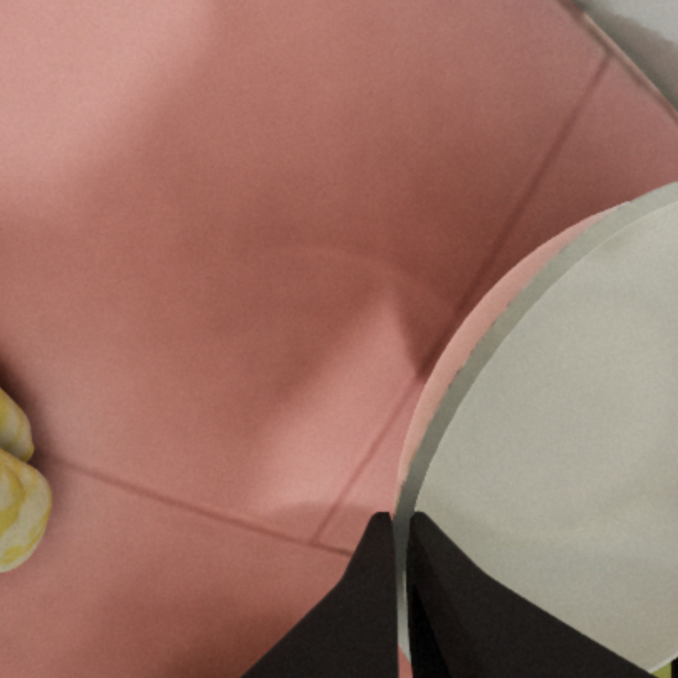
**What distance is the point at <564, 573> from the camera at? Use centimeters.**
18.1

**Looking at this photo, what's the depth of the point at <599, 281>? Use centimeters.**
15.6

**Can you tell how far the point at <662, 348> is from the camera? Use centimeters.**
17.1

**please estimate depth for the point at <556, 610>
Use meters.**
0.174

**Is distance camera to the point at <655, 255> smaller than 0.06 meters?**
No.

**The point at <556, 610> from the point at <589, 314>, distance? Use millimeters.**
96

